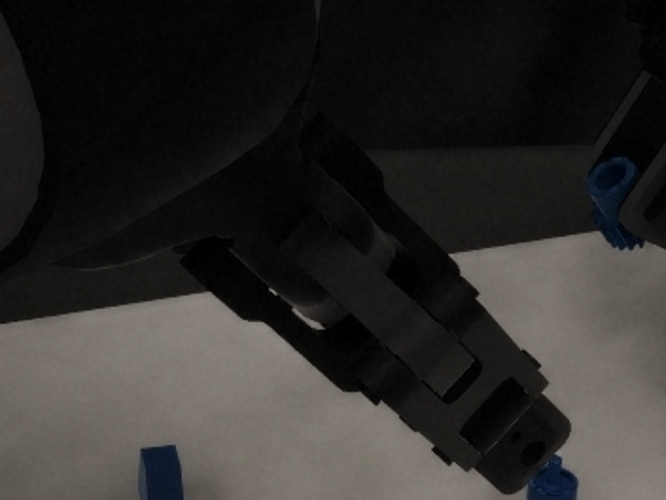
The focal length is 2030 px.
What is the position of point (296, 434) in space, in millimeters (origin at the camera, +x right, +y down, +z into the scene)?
(-10, 52, 570)

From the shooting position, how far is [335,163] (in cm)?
38.4

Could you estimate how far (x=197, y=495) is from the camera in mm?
545

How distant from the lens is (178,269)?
25.95 inches

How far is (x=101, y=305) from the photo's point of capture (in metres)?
0.639

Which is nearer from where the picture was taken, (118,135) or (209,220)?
(118,135)

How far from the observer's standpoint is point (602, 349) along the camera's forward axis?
2.006 feet

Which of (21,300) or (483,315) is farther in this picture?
(21,300)

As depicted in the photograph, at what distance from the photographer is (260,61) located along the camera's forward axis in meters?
0.178

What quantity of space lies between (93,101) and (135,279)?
0.489m

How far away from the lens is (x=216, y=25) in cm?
16.9

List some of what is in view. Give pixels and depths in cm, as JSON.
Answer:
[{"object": "small blue gear", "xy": [610, 192], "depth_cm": 58.2}, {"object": "small blue flat block", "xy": [154, 485], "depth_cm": 51.2}]

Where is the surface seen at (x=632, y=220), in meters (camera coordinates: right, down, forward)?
(0.086, -0.008, 0.577)

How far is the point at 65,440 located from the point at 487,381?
0.717 ft

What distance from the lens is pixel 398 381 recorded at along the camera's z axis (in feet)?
1.154

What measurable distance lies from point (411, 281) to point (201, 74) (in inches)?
9.11

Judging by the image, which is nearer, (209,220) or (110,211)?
(110,211)
